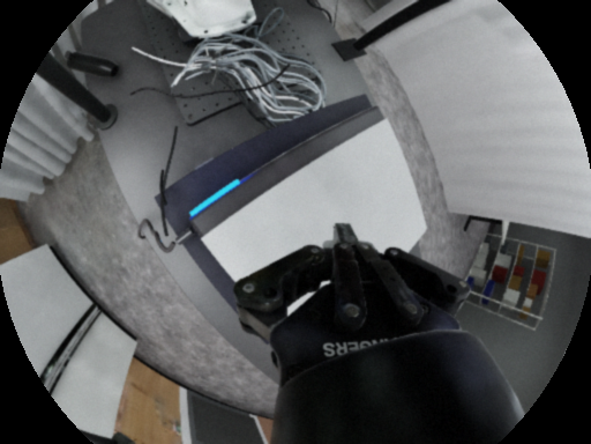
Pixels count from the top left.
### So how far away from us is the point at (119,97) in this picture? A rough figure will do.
9 in

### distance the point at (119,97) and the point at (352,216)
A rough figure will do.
19 in

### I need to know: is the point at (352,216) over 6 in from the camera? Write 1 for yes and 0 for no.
1

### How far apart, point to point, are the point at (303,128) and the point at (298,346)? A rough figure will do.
12 in

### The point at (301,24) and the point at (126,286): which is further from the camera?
The point at (126,286)

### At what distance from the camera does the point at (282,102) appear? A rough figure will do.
14 in

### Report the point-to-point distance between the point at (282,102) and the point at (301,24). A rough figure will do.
10 in

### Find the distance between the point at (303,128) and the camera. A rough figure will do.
11 in

